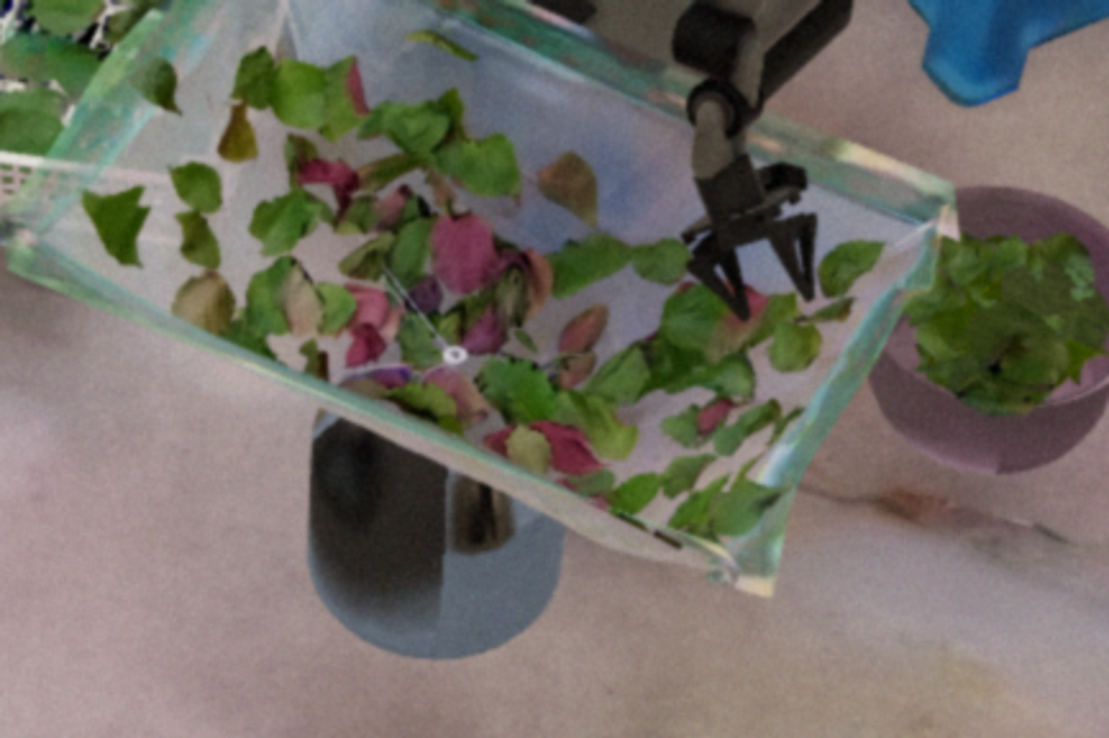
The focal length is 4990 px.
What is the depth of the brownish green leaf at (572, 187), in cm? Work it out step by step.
Real size ≈ 6.4 cm
Opposite edges: (549, 164), (596, 211)
Size in the image = sqrt((596 - 549)^2 + (211 - 164)^2) = 66 px
Depth = focal length * real size / size in the image = 4990 * 6.4 / 66 = 483.9 cm
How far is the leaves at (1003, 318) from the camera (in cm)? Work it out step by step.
Real size ≈ 20.0 cm
Opposite edges: (916, 338), (1101, 296)
Size in the image = sqrt((1101 - 916)^2 + (338 - 296)^2) = 190 px
Depth = focal length * real size / size in the image = 4990 * 20.0 / 190 = 525.3 cm
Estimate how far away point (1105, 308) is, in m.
5.113
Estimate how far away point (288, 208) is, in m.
4.802
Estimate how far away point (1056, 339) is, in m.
5.051
